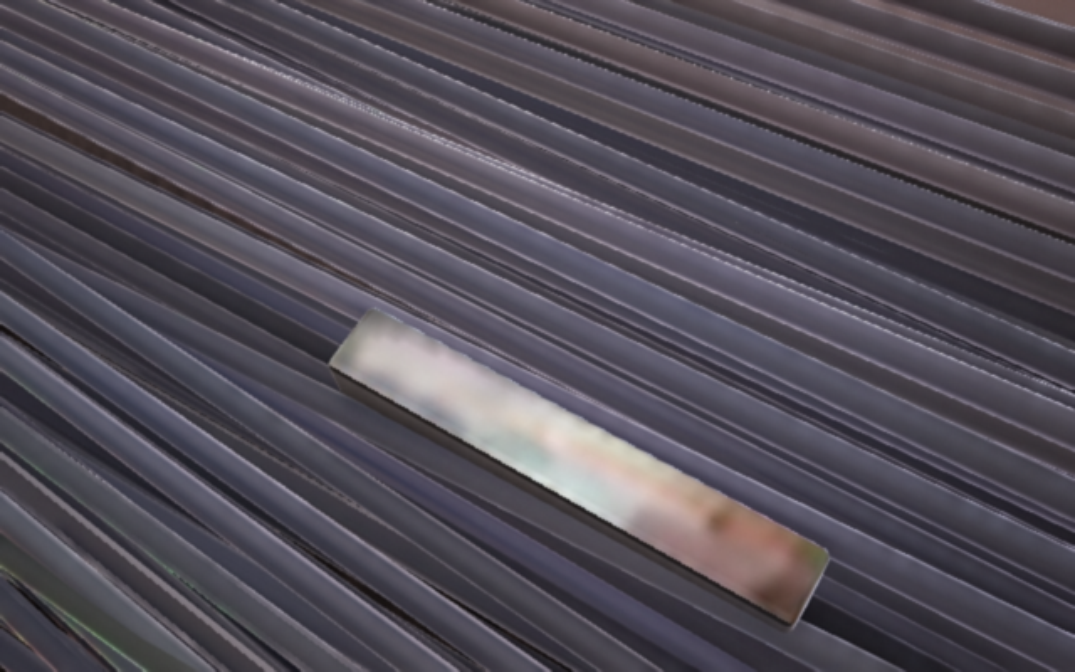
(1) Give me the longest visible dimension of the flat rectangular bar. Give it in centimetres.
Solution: 16.9
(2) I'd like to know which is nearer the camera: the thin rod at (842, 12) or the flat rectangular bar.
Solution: flat rectangular bar
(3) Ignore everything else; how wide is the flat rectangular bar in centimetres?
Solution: 2.9
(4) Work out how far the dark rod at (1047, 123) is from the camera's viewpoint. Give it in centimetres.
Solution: 43.8
